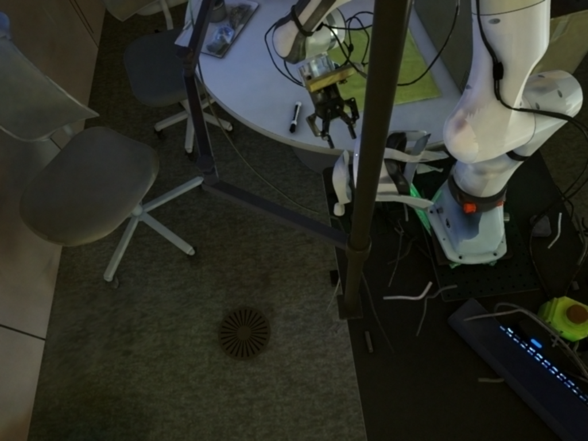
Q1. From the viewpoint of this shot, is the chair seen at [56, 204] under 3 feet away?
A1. nope

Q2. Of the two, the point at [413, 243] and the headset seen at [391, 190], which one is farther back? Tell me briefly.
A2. I think the point at [413, 243].

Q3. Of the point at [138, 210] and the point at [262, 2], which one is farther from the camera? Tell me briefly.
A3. It would be the point at [138, 210].

